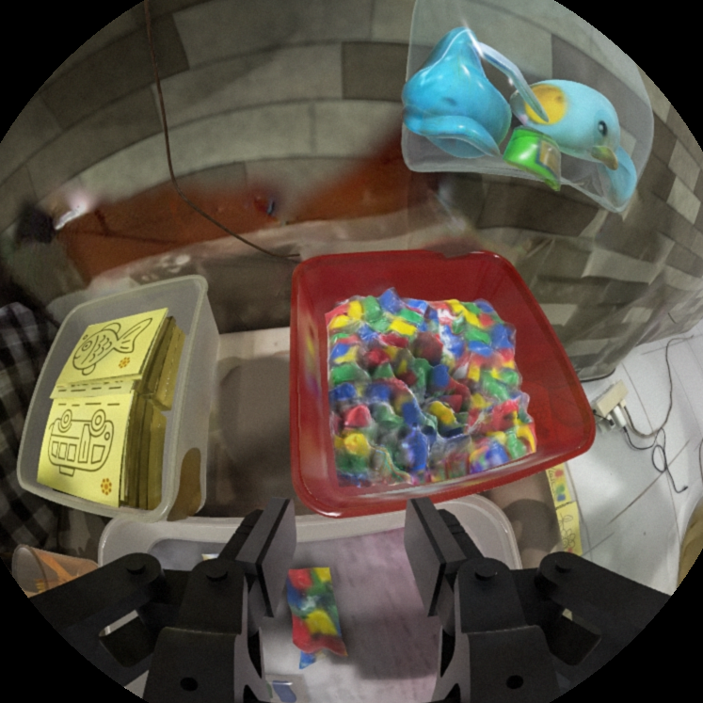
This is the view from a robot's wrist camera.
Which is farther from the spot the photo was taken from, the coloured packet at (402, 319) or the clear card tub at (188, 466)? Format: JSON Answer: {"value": "coloured packet"}
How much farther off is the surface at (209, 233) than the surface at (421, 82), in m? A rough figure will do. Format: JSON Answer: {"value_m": 0.12}
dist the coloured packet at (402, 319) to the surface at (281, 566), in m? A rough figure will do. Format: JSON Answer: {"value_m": 0.20}
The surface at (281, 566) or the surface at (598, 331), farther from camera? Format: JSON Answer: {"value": "surface at (598, 331)"}
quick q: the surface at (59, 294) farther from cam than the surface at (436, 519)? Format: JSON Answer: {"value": true}
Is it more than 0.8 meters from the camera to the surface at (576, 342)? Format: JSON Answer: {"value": false}
